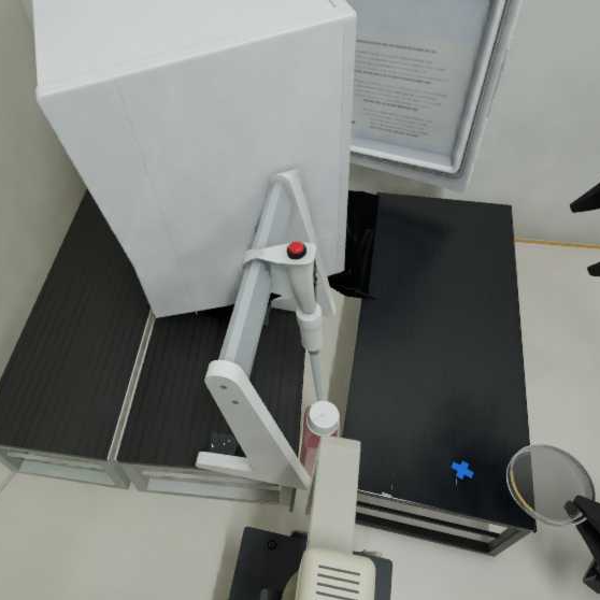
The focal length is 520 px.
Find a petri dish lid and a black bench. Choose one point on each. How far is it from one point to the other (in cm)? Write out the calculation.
Petri dish lid: at (537, 482), depth ≈ 59.5 cm
Black bench: at (416, 342), depth ≈ 76.4 cm
Difference in the image plane ≈ 17.2 cm
Depth difference = 76.4 − 59.5 = 16.9 cm
Distance = √(difference in the image plane² + depth difference²) = √(17.2² + 16.9²) = 24.1 cm
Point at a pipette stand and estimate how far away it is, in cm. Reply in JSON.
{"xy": [240, 395], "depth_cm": 46.5}
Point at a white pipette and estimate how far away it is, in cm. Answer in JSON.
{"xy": [299, 259], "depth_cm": 50.8}
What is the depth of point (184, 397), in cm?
73.0
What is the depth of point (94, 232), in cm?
93.2
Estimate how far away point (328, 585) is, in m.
0.334
